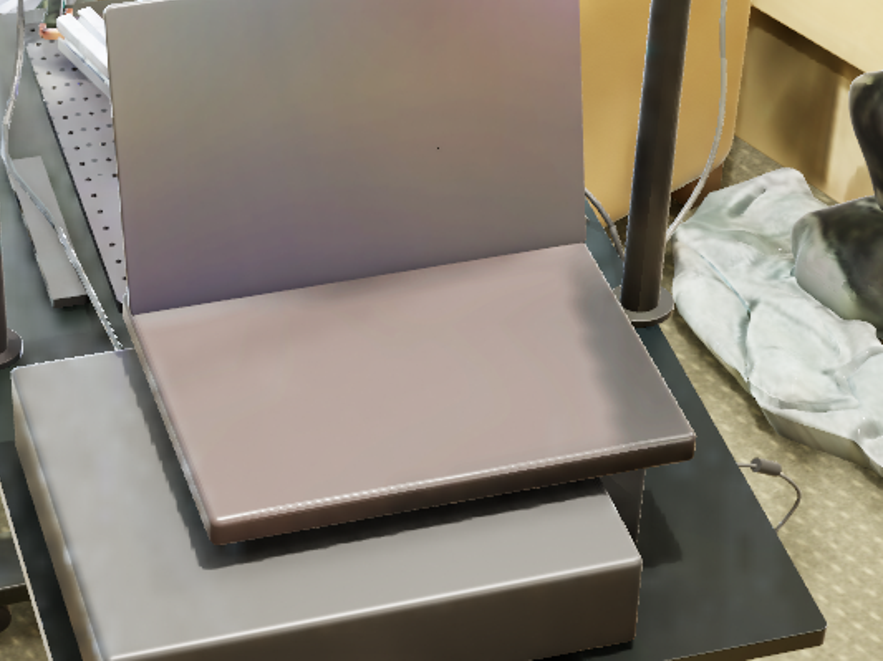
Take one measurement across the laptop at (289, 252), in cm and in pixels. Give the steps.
Actual size ≈ 39.9 cm
Endpoints: (125, 282), (584, 199)
Apparent size = √((584 − 125)² + (282 − 199)²) = 466 px
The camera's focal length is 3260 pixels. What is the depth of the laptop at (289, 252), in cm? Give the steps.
Depth = focal length × actual size / apparent size = 3260 × 39.9 / 466 = 279.1 cm
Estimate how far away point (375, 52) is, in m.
2.662
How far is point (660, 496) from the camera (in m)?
2.728
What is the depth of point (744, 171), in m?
4.348
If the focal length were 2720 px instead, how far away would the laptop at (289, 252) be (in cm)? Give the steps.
Depth = focal length × actual size / apparent size = 2720 × 39.9 / 466 = 232.9 cm
